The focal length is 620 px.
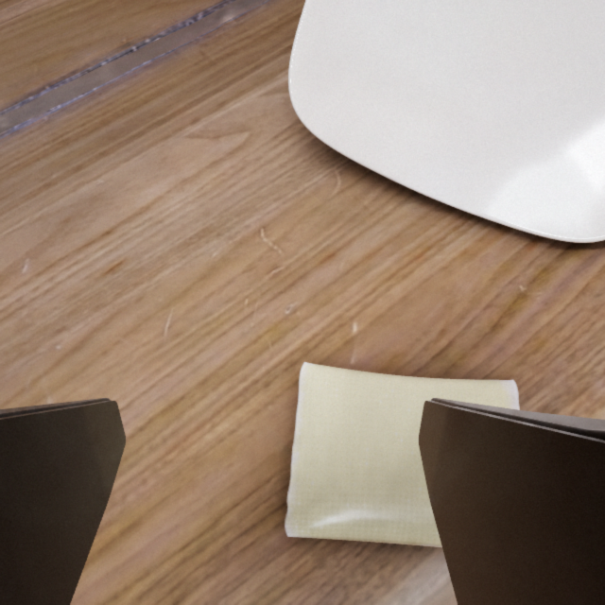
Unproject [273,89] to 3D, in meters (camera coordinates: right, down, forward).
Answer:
(-0.019, -0.138, 0.399)

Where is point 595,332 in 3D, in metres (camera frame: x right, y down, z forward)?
(0.151, 0.015, 0.318)

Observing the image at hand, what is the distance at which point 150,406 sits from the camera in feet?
0.984

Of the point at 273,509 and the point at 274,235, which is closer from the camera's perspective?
the point at 273,509

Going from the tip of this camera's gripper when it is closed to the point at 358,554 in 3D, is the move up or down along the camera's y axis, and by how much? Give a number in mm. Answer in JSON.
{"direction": "down", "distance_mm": 88}

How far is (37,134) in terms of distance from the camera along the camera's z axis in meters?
0.381

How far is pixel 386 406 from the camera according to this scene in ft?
0.931

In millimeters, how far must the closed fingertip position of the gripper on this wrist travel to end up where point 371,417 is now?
169

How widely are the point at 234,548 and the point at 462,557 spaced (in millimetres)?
198

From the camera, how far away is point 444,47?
0.330 metres

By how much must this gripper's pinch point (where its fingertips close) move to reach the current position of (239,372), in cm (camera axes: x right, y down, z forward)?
(-2.5, 1.3, 18.9)

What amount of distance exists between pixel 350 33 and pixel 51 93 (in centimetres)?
20.1

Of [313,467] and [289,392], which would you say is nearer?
[313,467]

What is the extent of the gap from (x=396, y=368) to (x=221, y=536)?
0.115 m

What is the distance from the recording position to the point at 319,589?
0.262 m

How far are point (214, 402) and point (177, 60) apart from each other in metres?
0.241

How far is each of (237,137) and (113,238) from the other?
3.92 inches

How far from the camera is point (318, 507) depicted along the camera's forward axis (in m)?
0.264

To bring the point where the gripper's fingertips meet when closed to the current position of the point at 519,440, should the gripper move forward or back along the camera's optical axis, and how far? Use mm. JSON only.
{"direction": "back", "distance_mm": 50}

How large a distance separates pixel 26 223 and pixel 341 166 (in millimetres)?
185

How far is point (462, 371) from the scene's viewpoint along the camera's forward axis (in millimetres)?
308

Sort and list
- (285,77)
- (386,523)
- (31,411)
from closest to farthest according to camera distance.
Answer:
(31,411)
(386,523)
(285,77)

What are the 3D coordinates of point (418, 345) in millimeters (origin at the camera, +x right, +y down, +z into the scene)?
(59, 22, 315)

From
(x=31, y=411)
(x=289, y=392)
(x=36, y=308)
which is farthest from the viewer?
(x=36, y=308)

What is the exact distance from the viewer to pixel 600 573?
0.052 metres

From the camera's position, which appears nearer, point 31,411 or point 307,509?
point 31,411

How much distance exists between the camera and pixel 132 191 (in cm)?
36.1
